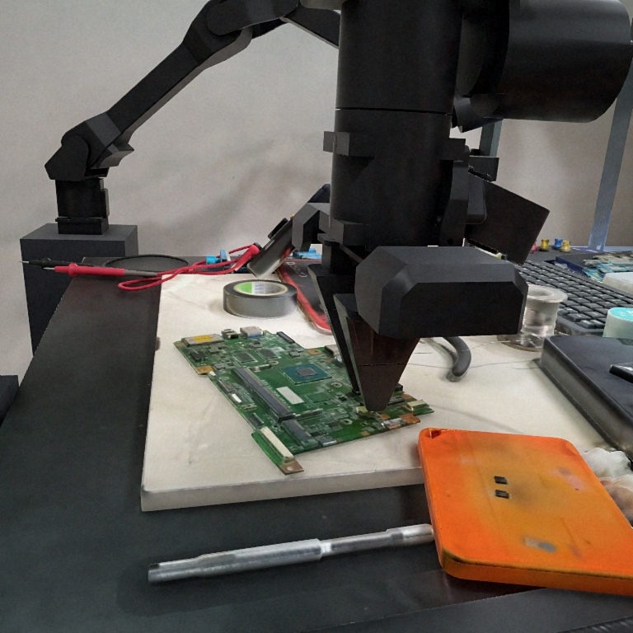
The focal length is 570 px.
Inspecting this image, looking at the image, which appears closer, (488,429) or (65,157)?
(488,429)

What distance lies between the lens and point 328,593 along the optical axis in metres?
0.22

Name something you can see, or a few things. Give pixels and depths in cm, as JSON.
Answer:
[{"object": "black multimeter", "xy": [266, 255], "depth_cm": 60.5}, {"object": "green circuit board", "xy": [307, 396], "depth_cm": 34.8}, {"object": "black electrical tape roll", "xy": [255, 301], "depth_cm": 49.0}, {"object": "silver rod", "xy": [165, 569], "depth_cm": 21.6}, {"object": "red test probe", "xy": [76, 270], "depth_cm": 63.6}]

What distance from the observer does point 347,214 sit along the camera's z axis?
0.27 meters

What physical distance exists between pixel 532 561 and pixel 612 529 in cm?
4.6

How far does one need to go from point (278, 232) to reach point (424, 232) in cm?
34.1

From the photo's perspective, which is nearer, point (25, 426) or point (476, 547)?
point (476, 547)

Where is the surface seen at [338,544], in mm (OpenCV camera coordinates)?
(9, 94, 234)

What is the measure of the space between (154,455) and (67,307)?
0.31 metres

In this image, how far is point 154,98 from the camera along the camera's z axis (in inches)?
30.56

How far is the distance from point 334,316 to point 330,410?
0.186ft

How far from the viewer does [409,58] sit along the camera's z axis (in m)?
0.24

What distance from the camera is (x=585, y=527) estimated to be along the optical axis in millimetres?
234

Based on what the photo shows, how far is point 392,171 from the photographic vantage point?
259 millimetres

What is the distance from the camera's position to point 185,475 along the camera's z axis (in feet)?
0.88

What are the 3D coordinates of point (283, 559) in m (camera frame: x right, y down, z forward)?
(-0.013, 0.097, 0.226)

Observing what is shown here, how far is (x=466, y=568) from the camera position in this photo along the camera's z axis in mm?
213

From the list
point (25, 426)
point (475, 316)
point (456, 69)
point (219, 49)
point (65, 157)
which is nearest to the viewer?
point (475, 316)
